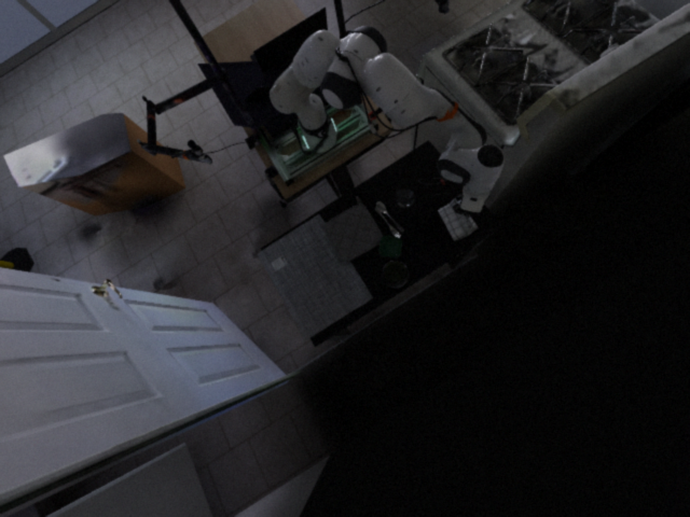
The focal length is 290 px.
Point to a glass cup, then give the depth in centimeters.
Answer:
[405,193], 125.3 centimeters

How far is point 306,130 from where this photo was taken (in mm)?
1221

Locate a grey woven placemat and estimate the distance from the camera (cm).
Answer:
(307, 292), 123.0 cm

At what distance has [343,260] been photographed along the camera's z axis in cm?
123.0

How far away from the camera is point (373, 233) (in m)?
1.240

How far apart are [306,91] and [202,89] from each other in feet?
1.395

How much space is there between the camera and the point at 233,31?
5.531 feet

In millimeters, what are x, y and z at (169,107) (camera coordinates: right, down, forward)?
(-675, -584, 1126)

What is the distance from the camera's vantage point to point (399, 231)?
48.57 inches

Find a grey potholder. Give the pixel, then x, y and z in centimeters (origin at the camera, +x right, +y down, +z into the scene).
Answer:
(347,225), at (1.2, -14.3, 126.7)

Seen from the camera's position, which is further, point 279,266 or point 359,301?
point 279,266

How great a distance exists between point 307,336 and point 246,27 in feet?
5.797

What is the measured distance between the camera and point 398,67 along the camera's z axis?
27.87 inches

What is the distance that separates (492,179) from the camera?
0.827 m

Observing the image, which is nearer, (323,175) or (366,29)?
(366,29)

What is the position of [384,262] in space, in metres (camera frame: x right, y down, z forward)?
(0.163, 0.016, 1.212)

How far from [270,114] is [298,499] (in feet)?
5.875

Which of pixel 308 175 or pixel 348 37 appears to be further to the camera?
pixel 308 175

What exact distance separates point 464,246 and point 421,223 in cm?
19.4

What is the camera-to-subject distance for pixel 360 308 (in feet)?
3.877

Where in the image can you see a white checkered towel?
[463,228]
